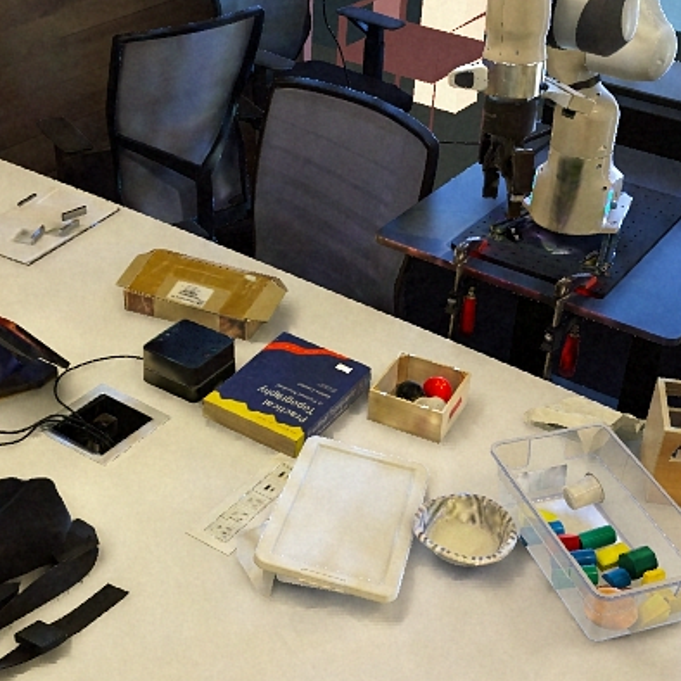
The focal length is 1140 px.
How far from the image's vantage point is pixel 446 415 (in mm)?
1860

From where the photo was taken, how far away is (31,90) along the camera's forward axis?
127.86 inches

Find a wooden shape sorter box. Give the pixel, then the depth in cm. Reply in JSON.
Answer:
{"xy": [661, 438], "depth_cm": 170.9}

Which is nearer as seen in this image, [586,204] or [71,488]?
[71,488]

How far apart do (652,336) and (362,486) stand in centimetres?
56.4

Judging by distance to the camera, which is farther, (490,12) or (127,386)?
(127,386)

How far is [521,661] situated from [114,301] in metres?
1.09

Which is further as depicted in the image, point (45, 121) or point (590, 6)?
point (45, 121)

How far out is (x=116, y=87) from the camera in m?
2.83

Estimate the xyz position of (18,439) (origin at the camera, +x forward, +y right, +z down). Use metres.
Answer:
(1.817, -0.518, 0.160)

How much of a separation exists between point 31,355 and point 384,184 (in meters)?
0.86

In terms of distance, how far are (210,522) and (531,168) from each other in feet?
2.26

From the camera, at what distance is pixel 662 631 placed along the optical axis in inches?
60.89

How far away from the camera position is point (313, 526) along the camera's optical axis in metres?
1.62

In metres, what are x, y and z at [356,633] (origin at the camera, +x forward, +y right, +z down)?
(1.516, 0.022, 0.393)

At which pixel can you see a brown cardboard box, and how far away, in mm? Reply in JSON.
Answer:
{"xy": [163, 284], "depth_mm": 2141}

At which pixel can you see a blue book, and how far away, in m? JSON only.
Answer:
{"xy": [294, 369], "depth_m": 1.949}

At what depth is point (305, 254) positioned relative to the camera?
8.418 feet

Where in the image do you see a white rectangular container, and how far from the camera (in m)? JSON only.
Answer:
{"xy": [344, 524], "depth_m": 1.641}

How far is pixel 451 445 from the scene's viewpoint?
1867 millimetres

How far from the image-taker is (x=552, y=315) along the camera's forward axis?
211.1 centimetres
